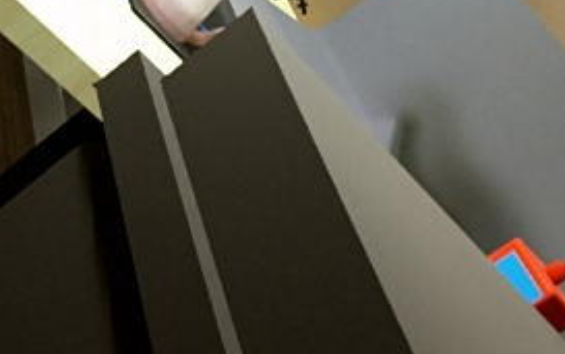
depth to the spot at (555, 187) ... 1.34 meters
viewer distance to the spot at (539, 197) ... 1.35 meters
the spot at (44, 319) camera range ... 0.63 meters
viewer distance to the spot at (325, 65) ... 1.63 meters
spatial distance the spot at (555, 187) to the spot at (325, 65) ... 0.41 meters
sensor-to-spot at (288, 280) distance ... 0.54 meters
